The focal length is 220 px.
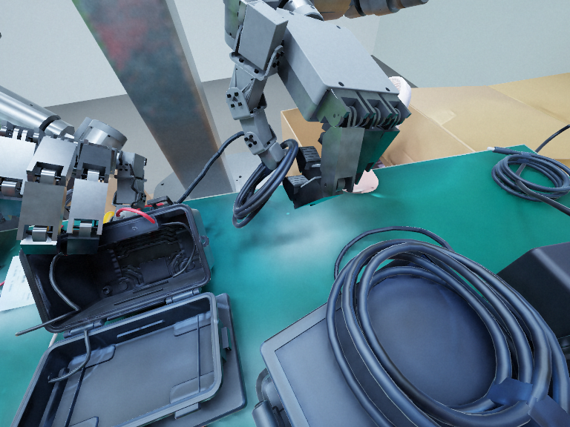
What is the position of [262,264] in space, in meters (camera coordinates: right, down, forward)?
(-0.033, 0.075, 0.331)

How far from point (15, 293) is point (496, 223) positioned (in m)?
0.721

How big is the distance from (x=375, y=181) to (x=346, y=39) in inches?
9.57

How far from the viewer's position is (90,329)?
236 millimetres

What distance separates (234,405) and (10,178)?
0.302 meters

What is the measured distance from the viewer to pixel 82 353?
9.49 inches

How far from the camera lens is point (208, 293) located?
0.253m

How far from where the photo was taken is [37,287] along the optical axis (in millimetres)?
231

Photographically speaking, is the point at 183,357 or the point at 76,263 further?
the point at 76,263

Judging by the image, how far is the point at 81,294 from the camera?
0.279 m

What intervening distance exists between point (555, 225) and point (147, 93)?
761mm

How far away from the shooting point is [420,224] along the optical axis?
357mm

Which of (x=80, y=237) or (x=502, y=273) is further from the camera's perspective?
(x=502, y=273)

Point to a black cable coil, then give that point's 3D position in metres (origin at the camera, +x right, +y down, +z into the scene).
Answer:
(247,195), at (-0.054, -0.026, 0.321)

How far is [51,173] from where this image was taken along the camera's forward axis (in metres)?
0.204

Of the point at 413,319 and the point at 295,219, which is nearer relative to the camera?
the point at 413,319

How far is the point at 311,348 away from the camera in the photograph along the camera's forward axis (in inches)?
5.82

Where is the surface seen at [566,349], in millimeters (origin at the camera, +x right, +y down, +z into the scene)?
(252, 122, 200)
